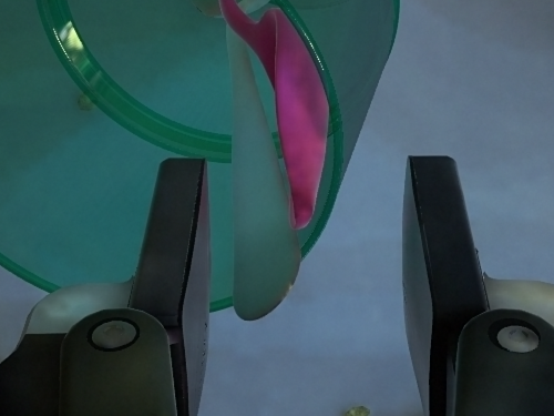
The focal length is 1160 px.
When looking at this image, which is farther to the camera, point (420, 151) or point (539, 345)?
point (420, 151)

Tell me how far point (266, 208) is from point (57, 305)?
0.077 metres

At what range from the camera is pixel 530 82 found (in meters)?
0.327

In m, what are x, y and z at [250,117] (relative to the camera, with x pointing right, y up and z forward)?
(-0.005, 0.018, 0.234)

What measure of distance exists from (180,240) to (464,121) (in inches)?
8.10

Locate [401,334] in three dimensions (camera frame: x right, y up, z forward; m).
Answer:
(0.042, -0.043, 0.391)

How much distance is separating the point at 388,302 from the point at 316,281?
0.98 inches

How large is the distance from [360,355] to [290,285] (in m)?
0.212

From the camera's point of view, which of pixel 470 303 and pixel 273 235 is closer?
pixel 470 303

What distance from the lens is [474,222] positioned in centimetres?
35.8

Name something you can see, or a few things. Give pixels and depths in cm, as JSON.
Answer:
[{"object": "spoon", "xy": [266, 235], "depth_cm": 20.8}]

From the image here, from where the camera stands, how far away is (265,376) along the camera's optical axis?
0.420m

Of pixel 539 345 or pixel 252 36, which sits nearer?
pixel 539 345

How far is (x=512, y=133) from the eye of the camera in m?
0.338

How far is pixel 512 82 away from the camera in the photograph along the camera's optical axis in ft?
1.078

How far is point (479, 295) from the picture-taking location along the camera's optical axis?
0.138m

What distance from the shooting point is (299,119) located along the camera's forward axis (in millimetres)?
187

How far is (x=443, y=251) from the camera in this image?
14.5cm
